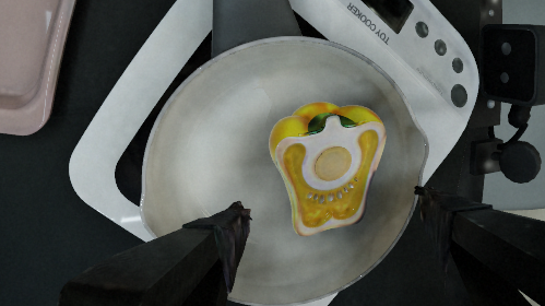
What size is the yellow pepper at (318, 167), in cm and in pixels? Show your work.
True size: about 4.5 cm
Edge pixels: (282, 179), (384, 147)
Size in pixels = sqrt((384 - 282)^2 + (179 - 147)^2) = 107 px
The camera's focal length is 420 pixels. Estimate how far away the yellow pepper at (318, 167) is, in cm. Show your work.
Distance = focal length * true size / size in pixels = 420 * 4.5 / 107 = 17.7 cm
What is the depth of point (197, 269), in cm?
9.8
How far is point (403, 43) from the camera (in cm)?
20.2
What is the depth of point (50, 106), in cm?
17.3
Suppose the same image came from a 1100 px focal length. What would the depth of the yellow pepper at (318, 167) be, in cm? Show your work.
Distance = focal length * true size / size in pixels = 1100 * 4.5 / 107 = 46.3 cm
